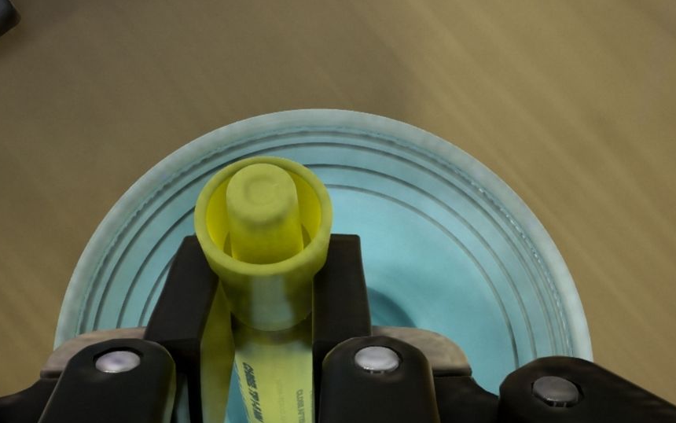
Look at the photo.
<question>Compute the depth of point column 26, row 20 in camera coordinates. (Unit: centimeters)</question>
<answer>30</answer>
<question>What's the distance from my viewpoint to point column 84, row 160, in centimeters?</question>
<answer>29</answer>
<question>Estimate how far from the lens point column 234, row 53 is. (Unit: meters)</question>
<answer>0.30</answer>
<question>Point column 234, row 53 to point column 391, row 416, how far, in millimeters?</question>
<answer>227</answer>
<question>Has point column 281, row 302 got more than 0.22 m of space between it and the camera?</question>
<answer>Nope.</answer>
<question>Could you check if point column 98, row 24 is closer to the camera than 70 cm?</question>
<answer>Yep.</answer>
